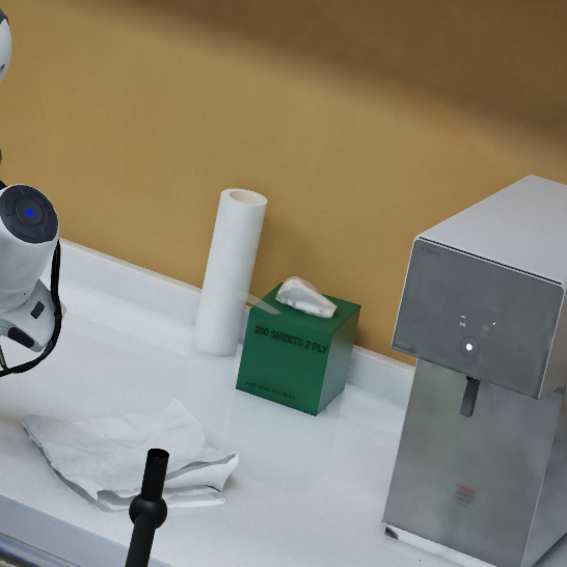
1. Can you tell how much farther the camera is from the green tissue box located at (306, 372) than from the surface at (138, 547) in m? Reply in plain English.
My estimate is 0.83m.
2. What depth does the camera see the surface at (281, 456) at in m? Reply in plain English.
It's roughly 2.81m from the lens.
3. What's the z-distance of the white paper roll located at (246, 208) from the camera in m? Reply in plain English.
Approximately 2.99m.
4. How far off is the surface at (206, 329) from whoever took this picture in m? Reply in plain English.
It's about 3.06m away.
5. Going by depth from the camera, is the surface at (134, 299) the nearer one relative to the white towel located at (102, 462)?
No
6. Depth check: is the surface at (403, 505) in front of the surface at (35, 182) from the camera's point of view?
Yes
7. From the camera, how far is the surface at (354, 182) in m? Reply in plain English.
Estimated at 3.00m.
